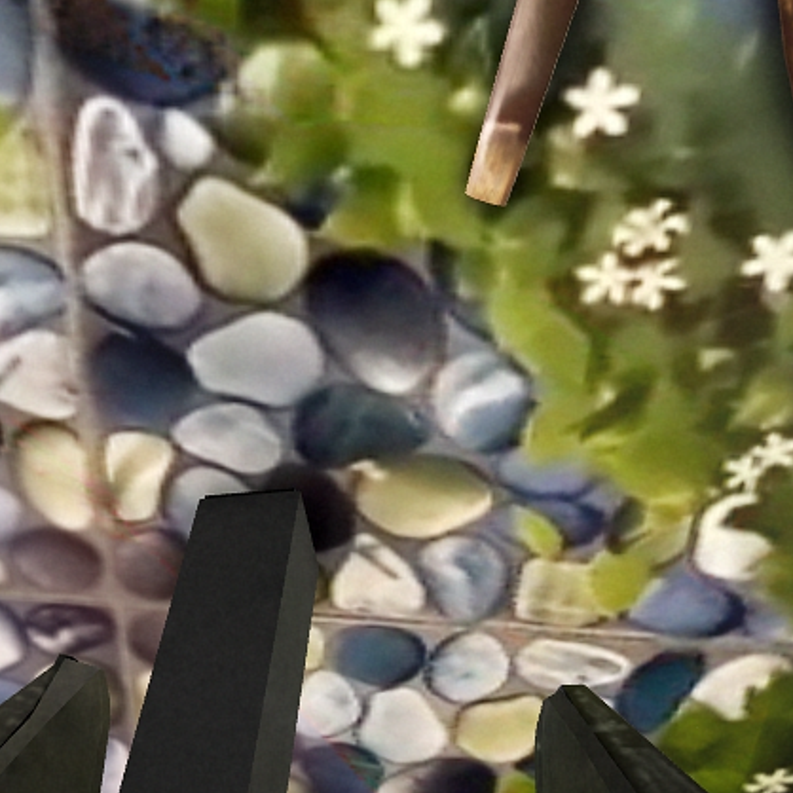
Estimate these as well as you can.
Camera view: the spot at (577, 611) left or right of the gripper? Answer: right
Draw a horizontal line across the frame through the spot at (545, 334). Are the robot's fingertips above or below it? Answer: below
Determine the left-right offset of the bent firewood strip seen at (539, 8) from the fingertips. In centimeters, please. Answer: right by 5.5 centimeters
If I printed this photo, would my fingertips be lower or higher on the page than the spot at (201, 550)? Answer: lower
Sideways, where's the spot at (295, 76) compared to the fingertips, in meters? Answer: left by 0.021 meters
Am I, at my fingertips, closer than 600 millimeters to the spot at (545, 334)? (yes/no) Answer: yes
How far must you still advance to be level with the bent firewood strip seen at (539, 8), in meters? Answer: approximately 0.283 meters
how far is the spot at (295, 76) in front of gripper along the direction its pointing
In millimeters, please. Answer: approximately 289 millimeters
